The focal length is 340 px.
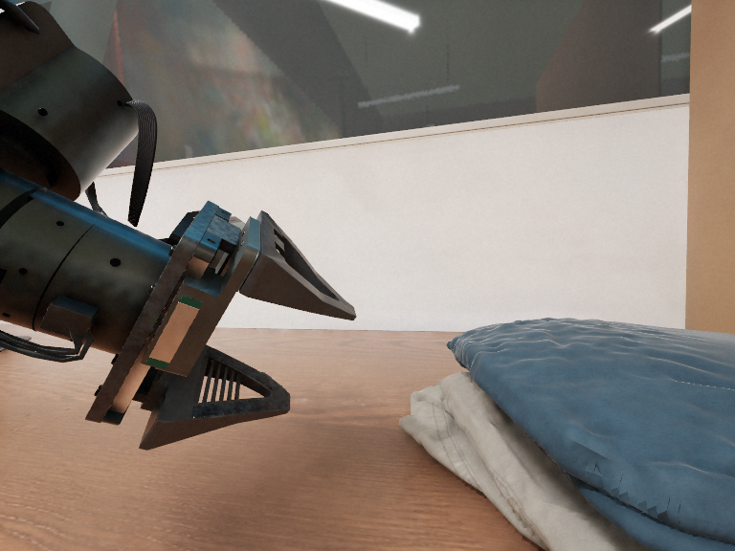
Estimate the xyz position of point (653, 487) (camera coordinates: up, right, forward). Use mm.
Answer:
(-70, 95, 113)

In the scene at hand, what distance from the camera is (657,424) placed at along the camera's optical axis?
0.14 metres

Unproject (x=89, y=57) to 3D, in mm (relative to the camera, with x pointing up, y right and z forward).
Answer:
(111, -141, 173)

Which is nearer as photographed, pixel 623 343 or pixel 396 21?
pixel 623 343

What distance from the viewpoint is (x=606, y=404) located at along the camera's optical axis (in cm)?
14.9

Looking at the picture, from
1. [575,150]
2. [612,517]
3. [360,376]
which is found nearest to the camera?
[612,517]

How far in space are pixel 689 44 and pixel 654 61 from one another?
52 mm

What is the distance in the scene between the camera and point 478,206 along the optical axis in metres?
0.62

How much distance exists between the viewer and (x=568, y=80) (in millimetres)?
598

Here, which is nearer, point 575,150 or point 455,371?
point 455,371

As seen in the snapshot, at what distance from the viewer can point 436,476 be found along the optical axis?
0.26 m

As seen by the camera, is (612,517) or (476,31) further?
(476,31)

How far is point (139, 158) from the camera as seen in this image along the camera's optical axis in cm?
18.2

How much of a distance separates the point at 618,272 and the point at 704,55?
13.01 inches

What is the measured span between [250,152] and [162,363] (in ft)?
2.16

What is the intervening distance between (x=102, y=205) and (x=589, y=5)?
3.556 feet

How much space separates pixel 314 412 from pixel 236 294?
47.1 centimetres

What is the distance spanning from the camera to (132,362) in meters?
0.14

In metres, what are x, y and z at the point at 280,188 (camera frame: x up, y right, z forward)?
(0.181, -0.181, 0.710)

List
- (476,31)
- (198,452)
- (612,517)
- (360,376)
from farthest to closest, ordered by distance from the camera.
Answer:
(476,31) > (360,376) > (198,452) > (612,517)

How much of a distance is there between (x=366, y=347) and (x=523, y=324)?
0.32m

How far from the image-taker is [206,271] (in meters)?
0.15

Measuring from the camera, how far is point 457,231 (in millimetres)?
637
